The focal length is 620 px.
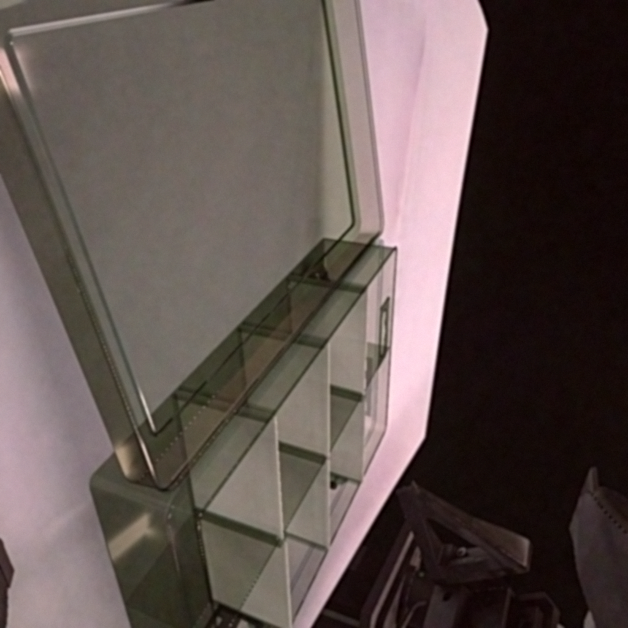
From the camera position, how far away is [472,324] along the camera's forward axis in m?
1.51

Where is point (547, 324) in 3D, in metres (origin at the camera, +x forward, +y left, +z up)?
(1.459, -0.548, -0.024)

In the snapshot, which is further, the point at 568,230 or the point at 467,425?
the point at 467,425

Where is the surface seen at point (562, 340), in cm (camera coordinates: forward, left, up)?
(144.3, -57.6, -6.0)

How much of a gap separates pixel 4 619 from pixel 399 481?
5.340 feet

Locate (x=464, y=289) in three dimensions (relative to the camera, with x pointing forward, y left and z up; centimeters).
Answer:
(149.1, -36.1, 5.8)

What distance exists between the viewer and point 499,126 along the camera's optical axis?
134.4 cm

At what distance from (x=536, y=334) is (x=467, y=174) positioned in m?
0.41

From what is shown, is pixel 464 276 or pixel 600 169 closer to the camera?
pixel 600 169

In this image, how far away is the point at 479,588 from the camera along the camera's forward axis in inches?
14.12

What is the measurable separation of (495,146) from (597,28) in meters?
0.30

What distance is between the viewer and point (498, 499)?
5.182 ft

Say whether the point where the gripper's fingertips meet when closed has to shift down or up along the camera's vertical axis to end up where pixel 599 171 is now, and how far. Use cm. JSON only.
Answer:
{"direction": "up", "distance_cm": 34.1}

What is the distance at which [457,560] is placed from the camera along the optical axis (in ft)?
1.18

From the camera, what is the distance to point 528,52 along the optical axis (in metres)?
1.30

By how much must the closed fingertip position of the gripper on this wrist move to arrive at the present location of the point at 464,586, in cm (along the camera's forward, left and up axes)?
(26.2, -9.0, -12.3)

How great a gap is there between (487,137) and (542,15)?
0.875 feet

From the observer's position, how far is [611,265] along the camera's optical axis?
1.37m

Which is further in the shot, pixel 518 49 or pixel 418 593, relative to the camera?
pixel 518 49

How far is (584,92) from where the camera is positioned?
131.5cm

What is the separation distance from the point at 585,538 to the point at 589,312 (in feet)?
4.70

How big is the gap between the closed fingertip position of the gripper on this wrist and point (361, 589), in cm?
69.9

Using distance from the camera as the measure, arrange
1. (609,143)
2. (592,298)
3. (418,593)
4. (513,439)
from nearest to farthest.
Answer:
(418,593) → (609,143) → (592,298) → (513,439)

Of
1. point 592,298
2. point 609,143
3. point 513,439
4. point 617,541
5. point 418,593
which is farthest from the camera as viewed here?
point 513,439

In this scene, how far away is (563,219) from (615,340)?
0.30 meters

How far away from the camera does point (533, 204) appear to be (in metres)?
1.41
